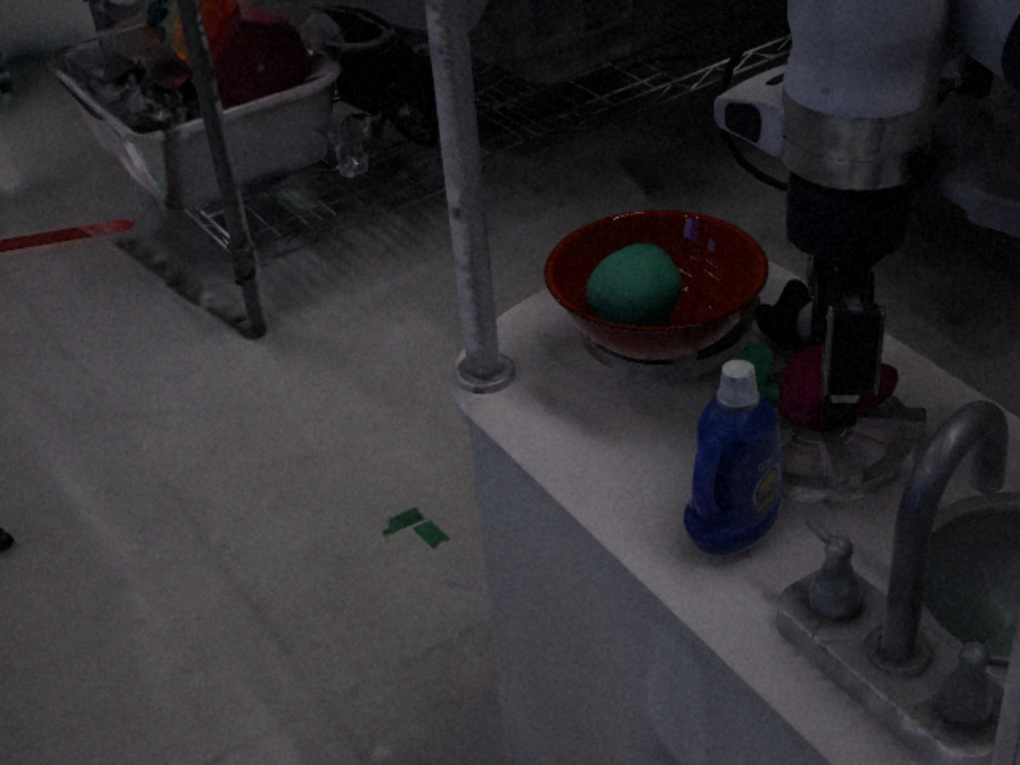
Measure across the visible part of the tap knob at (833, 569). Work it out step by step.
True size ≈ 5.1 cm
Opposite edges: (831, 533), (836, 619)
Apparent size = √((836 - 831)² + (619 - 533)²) = 86 px
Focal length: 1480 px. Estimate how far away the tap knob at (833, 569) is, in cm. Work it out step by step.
Distance = focal length · true size / apparent size = 1480 · 5.1 / 86 = 87.8 cm
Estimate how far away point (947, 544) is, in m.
0.943
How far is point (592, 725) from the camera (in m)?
1.094
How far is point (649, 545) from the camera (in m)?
0.939
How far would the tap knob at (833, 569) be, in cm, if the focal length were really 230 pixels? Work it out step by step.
Distance = focal length · true size / apparent size = 230 · 5.1 / 86 = 13.6 cm
